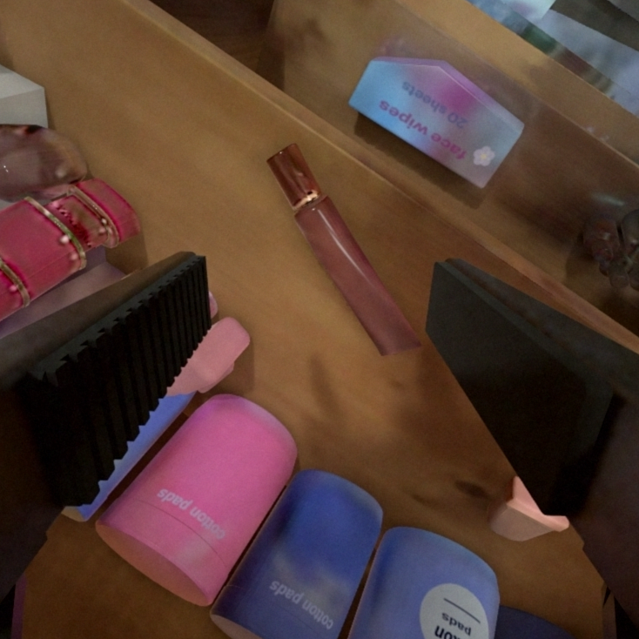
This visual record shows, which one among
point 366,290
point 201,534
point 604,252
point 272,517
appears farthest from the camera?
point 604,252

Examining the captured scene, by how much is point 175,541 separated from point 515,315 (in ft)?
0.82

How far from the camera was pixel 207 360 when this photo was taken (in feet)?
0.77

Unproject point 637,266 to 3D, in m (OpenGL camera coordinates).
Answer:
(0.337, 0.056, -0.406)

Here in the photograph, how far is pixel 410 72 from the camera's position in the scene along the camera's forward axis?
41.1cm

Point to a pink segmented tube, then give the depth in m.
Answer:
(55,229), 0.206 m

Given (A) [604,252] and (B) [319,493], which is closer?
(B) [319,493]

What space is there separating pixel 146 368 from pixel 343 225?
0.421ft

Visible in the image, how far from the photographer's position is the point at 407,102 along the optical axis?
1.380 feet

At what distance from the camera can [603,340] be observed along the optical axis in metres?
0.05

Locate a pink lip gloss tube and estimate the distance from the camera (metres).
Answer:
(334, 249), 0.177 metres

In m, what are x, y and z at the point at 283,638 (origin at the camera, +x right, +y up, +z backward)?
(-0.023, -0.201, -0.241)

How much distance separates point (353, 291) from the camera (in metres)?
0.19

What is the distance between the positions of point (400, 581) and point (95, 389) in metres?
0.32

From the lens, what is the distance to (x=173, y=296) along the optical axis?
8.0 cm

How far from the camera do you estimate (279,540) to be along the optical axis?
0.29m

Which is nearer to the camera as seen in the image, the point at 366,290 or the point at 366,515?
the point at 366,290

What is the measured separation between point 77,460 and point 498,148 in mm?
468

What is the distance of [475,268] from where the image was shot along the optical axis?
0.09 meters
